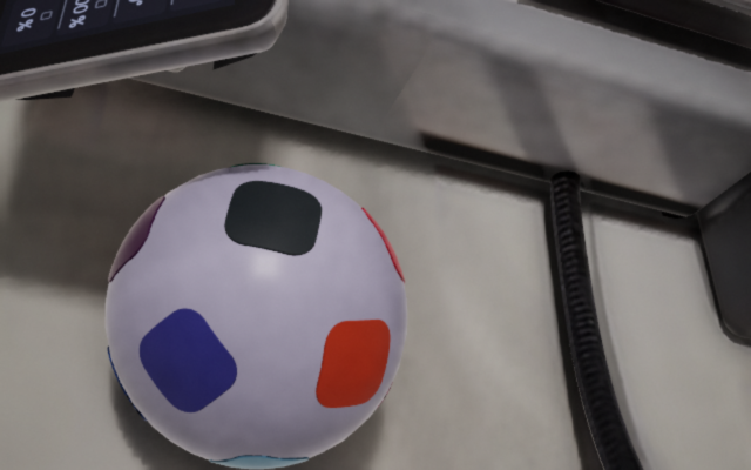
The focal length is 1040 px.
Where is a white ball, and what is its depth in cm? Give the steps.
Location: (261, 355)
Opposite edges: (105, 316), (407, 316)
Apparent size = 407 − 105 = 302 px
Real size ≈ 6.3 cm
Depth = focal length × real size ÷ apparent size = 1040 × 6.3 ÷ 302 = 21.7 cm
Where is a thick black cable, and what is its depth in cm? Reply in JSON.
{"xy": [617, 451], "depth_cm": 26.6}
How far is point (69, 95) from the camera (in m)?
0.21
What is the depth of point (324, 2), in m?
0.27
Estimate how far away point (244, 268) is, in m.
0.20
